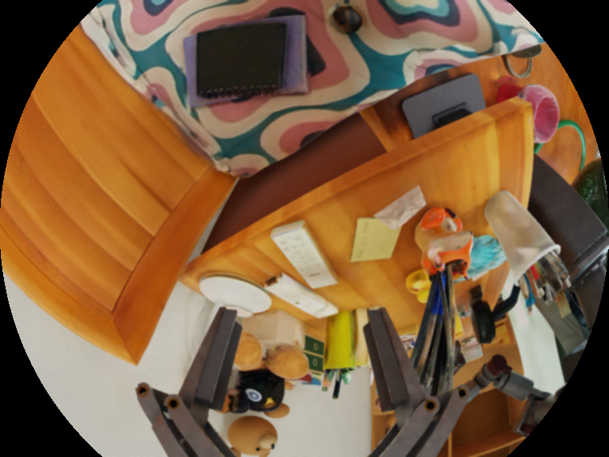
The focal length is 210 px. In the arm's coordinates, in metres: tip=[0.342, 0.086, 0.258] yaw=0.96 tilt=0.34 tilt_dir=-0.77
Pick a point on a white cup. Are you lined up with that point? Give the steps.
White cup: pixel (508, 230)
Going straight down, the gripper lands at: (314, 133)
Error right in the picture ≈ 0.230 m
Error up in the picture ≈ 0.023 m (measured in the arm's xy plane; from this camera angle, the point appears below the landing spot)
Picture right, in the arm's axes = (cos(yaw), sin(yaw)) = (cos(0.96), sin(0.96)) = (0.574, 0.819)
Picture up, in the arm's axes = (-sin(yaw), cos(yaw)) = (-0.819, 0.574)
Move = error right × picture right + error up × picture up = 0.230 × (0.574, 0.819) + 0.023 × (-0.819, 0.574) = (0.113, 0.202) m
New position = tip + move = (0.342, 0.086) + (0.113, 0.202) = (0.455, 0.288) m
Length of the move = √(0.113² + 0.202²) = 0.231 m
Lined up (within 0.02 m)? 0.231 ≥ 0.02, so no
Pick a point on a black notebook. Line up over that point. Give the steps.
Black notebook: pixel (255, 60)
Going straight down, the gripper lands at: (314, 133)
Error right in the picture ≈ -0.095 m
Error up in the picture ≈ 0.148 m
Picture right, in the arm's axes = (cos(yaw), sin(yaw)) = (cos(0.96), sin(0.96)) = (0.574, 0.819)
Picture up, in the arm's axes = (-sin(yaw), cos(yaw)) = (-0.819, 0.574)
Move = error right × picture right + error up × picture up = -0.095 × (0.574, 0.819) + 0.148 × (-0.819, 0.574) = (-0.176, 0.007) m
New position = tip + move = (0.342, 0.086) + (-0.176, 0.007) = (0.166, 0.093) m
Length of the move = √((-0.176)² + 0.007²) = 0.176 m
Lined up to begin with (within 0.02 m)? 0.176 ≥ 0.02, so no
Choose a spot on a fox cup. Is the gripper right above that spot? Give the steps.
Fox cup: pixel (448, 247)
Going straight down, the gripper lands at: (314, 133)
Error right in the picture ≈ 0.145 m
Error up in the picture ≈ -0.003 m
Picture right, in the arm's axes = (cos(yaw), sin(yaw)) = (cos(0.96), sin(0.96)) = (0.574, 0.819)
Picture up, in the arm's axes = (-sin(yaw), cos(yaw)) = (-0.819, 0.574)
Move = error right × picture right + error up × picture up = 0.145 × (0.574, 0.819) + (-0.003) × (-0.819, 0.574) = (0.086, 0.117) m
New position = tip + move = (0.342, 0.086) + (0.086, 0.117) = (0.428, 0.203) m
Length of the move = √(0.086² + 0.117²) = 0.145 m
Lined up (within 0.02 m)? 0.145 ≥ 0.02, so no
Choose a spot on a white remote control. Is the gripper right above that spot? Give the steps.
White remote control: pixel (294, 248)
Going straight down, the gripper lands at: (314, 133)
Error right in the picture ≈ -0.017 m
Error up in the picture ≈ -0.064 m
Picture right, in the arm's axes = (cos(yaw), sin(yaw)) = (cos(0.96), sin(0.96)) = (0.574, 0.819)
Picture up, in the arm's axes = (-sin(yaw), cos(yaw)) = (-0.819, 0.574)
Move = error right × picture right + error up × picture up = -0.017 × (0.574, 0.819) + (-0.064) × (-0.819, 0.574) = (0.043, -0.051) m
New position = tip + move = (0.342, 0.086) + (0.043, -0.051) = (0.385, 0.035) m
Length of the move = √(0.043² + (-0.051)²) = 0.067 m
Lined up (within 0.02 m)? 0.067 ≥ 0.02, so no
